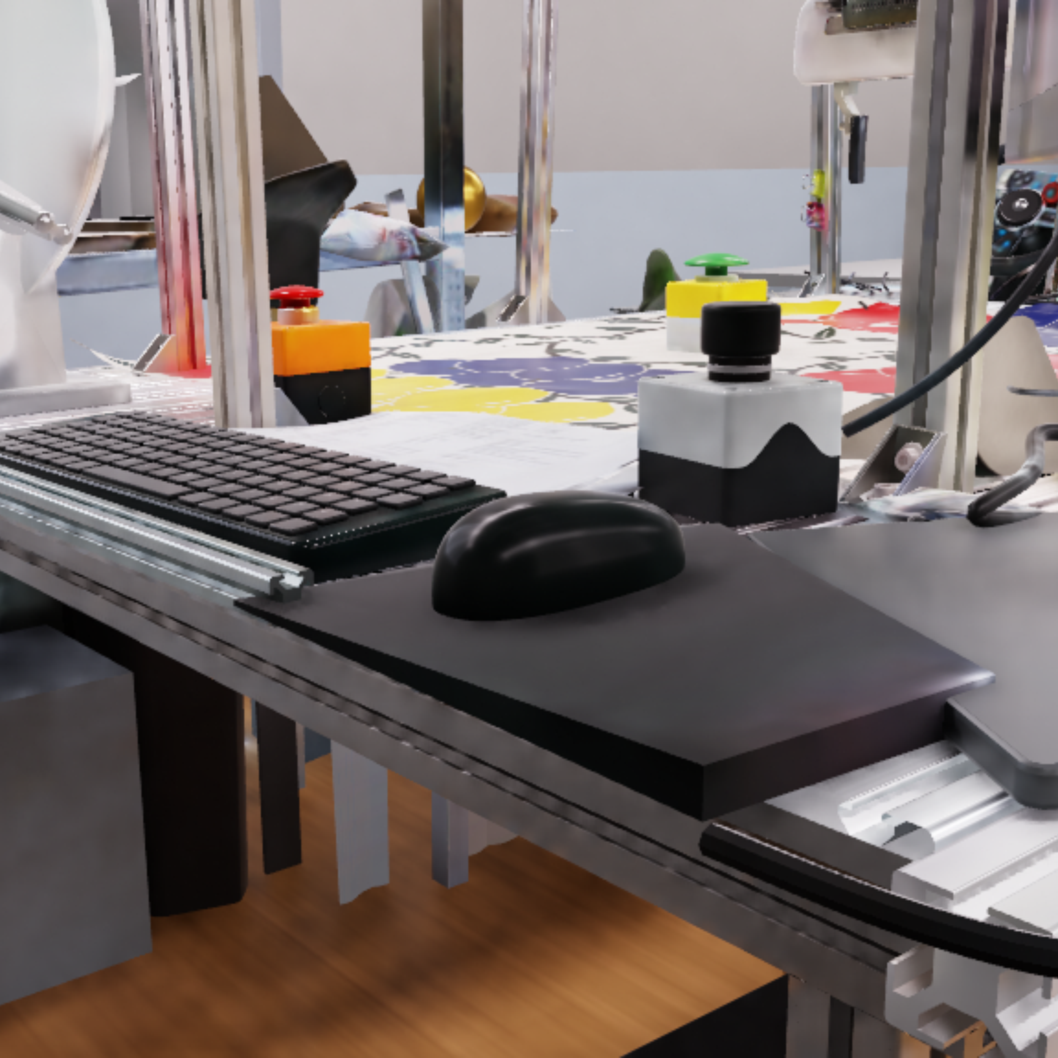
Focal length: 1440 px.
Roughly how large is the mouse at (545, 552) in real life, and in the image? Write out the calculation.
Physical size ≈ 9.6 cm
Endpoints: (433, 568), (682, 533)
Size in pixels = √((682 - 433)² + (568 - 533)²) = 251 px
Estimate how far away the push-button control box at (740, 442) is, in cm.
66.9
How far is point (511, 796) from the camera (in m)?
0.538
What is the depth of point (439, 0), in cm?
189.0
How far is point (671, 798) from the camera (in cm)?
36.5
